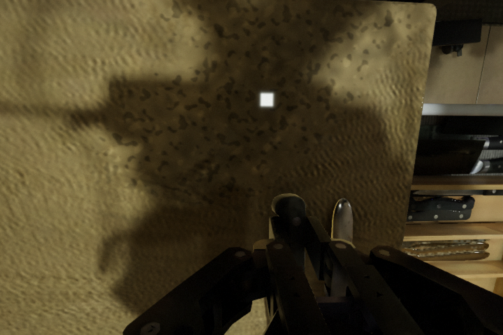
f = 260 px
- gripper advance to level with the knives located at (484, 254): 0.175 m
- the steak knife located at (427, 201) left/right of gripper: right
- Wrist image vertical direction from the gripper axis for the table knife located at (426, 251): down
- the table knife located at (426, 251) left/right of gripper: right
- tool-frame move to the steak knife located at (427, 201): right 0.223 m / down 0.046 m / forward 0.176 m
